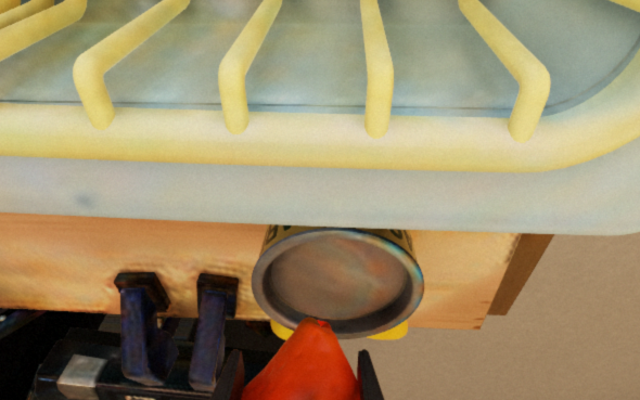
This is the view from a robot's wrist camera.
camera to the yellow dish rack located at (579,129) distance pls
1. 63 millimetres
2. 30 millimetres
1.
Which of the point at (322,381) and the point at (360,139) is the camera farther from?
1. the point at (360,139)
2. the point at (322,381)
2.
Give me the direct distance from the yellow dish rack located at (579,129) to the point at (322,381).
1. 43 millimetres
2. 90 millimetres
2.
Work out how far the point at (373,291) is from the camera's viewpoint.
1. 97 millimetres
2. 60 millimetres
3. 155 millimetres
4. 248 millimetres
3.
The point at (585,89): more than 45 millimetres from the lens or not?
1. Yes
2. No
1.
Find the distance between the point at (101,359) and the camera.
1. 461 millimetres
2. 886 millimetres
1.
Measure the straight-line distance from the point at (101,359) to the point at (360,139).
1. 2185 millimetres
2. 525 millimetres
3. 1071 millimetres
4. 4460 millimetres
2.
